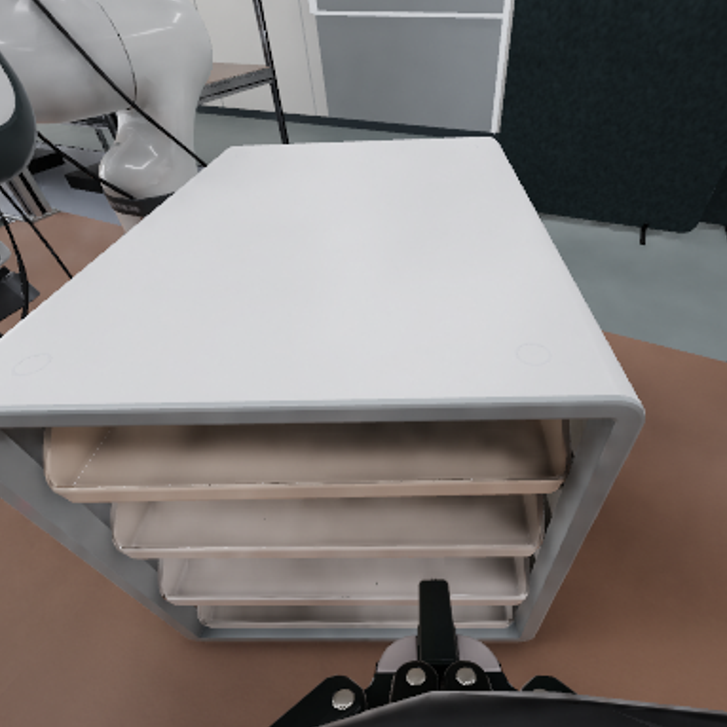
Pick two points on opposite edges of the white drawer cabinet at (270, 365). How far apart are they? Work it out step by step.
True span ≈ 40.7 cm
Endpoints: (146, 216), (500, 641)
Apparent span = sqrt((500 - 146)^2 + (641 - 216)^2) = 553 px
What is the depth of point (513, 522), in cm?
26.5
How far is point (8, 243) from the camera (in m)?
0.897
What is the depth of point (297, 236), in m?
0.257
